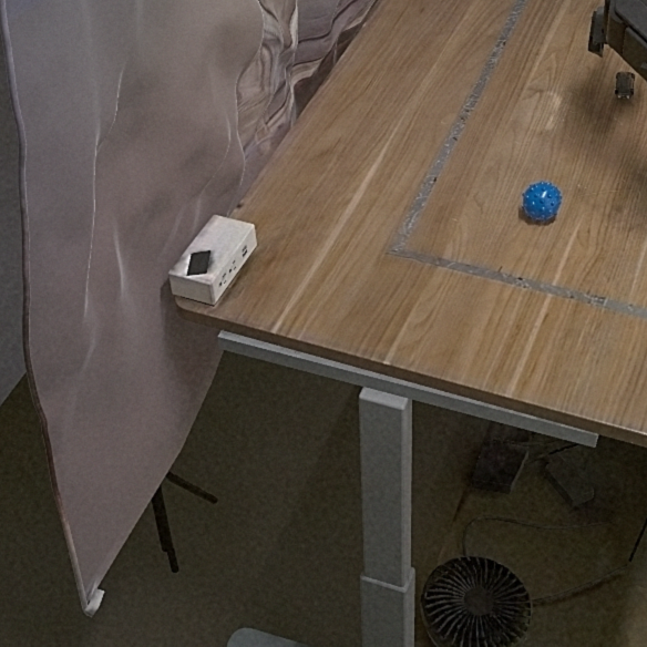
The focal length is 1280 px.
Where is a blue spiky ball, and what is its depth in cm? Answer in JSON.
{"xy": [544, 202], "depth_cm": 193.9}
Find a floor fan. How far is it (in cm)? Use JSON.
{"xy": [485, 606], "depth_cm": 235.2}
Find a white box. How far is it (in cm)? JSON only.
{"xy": [219, 242], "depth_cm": 188.6}
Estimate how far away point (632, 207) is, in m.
1.994
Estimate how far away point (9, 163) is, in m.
2.692
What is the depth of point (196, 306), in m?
1.851
